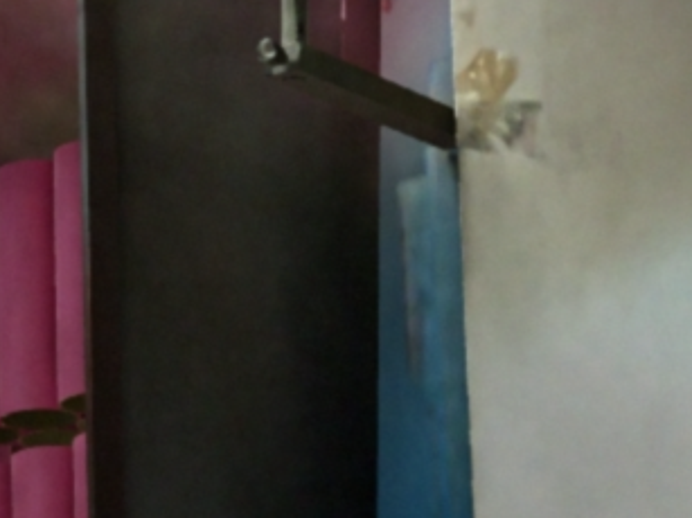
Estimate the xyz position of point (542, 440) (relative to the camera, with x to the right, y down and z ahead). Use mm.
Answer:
(105, 97, 1712)

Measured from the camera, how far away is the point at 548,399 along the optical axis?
171.4 cm

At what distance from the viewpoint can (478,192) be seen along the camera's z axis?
69.90 inches

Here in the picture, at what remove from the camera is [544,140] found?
175.2cm

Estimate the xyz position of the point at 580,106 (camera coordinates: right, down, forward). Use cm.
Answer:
(12.8, -8.3, 174.0)

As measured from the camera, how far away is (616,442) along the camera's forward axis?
1.68 m

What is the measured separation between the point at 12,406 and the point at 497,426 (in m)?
0.42

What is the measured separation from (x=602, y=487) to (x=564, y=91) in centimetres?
22.5

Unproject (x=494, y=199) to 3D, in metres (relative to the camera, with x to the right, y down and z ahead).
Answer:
(0.082, -0.033, 1.767)

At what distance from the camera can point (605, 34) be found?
1739 mm

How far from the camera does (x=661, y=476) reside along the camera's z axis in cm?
165.6

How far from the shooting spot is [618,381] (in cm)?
168.6

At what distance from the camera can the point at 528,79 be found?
176.8 cm

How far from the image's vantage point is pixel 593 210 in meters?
1.72
